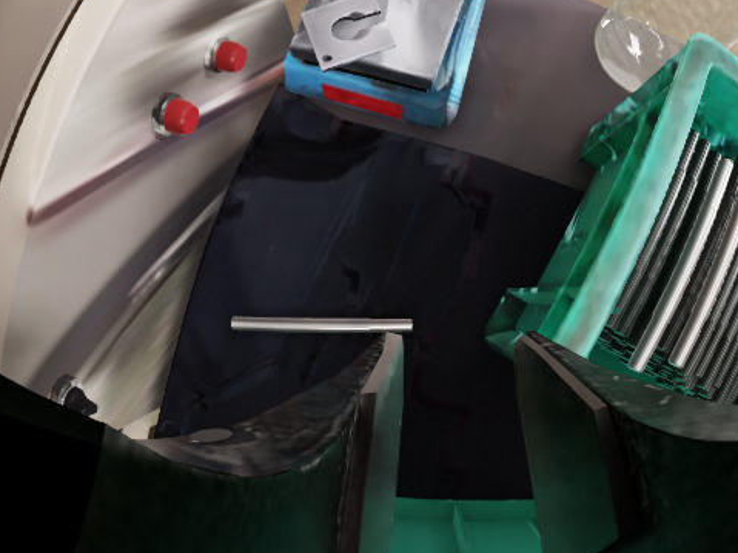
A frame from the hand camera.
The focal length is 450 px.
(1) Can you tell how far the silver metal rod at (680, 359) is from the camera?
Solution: about 19.2 centimetres
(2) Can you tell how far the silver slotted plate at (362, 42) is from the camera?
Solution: about 27.0 centimetres
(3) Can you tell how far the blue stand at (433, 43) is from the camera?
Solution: about 27.3 centimetres
